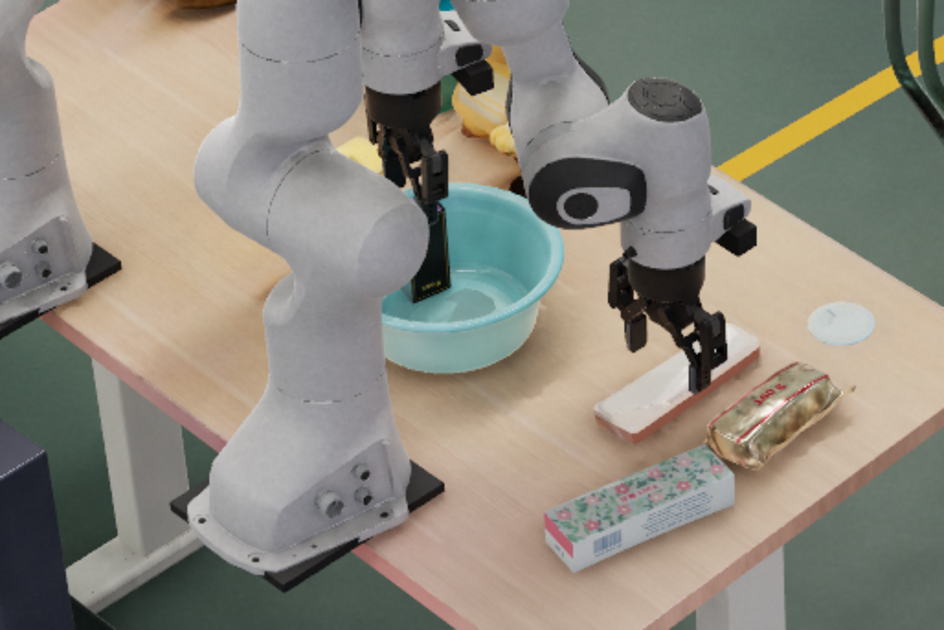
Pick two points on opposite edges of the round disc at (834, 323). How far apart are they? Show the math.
Actual span: about 6.8 cm
Edge pixels: (808, 323), (876, 323)
Span in the image = 876 - 808 = 68 px
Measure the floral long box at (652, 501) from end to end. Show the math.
Actual span: about 18.7 cm
Edge pixels: (549, 546), (729, 469)
Span in the image = sqrt((729 - 549)^2 + (546 - 469)^2) = 196 px
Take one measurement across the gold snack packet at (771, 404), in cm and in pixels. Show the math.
Actual span: about 6.3 cm
Edge pixels: (756, 385), (796, 435)
Span in the image = sqrt((796 - 756)^2 + (435 - 385)^2) = 64 px
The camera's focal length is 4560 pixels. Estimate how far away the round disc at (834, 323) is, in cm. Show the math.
Distance from the camera = focal length * actual span / span in the image = 4560 * 6.8 / 68 = 456.0 cm
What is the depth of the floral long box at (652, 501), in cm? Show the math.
Distance from the camera = focal length * actual span / span in the image = 4560 * 18.7 / 196 = 435.1 cm
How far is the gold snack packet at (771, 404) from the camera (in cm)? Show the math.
Distance from the camera = focal length * actual span / span in the image = 4560 * 6.3 / 64 = 448.9 cm
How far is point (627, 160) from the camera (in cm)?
425.3
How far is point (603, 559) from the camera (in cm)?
431.0
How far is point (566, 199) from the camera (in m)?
4.254
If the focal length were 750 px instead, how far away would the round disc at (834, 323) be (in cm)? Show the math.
Distance from the camera = focal length * actual span / span in the image = 750 * 6.8 / 68 = 75.0 cm
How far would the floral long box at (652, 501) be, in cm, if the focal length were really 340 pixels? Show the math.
Distance from the camera = focal length * actual span / span in the image = 340 * 18.7 / 196 = 32.4 cm
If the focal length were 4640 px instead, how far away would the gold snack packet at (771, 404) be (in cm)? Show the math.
Distance from the camera = focal length * actual span / span in the image = 4640 * 6.3 / 64 = 456.8 cm
